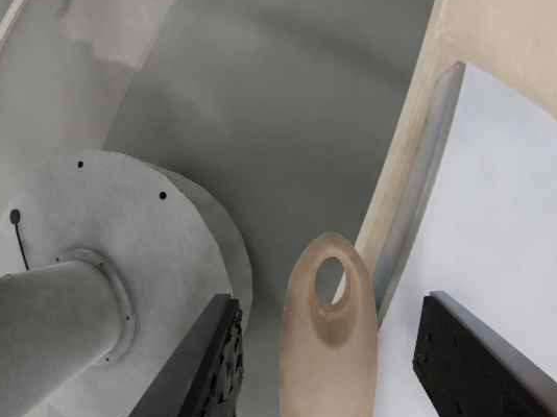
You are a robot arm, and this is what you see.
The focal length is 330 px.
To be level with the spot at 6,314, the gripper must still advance 14.1 cm.
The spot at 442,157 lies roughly 6.0 cm from the fingertips.
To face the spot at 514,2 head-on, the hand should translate 9.6 cm to the right and 13.0 cm up.
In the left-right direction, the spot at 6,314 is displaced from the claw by 28.8 cm to the left.
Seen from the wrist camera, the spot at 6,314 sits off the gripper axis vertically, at 8.0 cm down.
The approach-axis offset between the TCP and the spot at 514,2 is 5.2 cm.
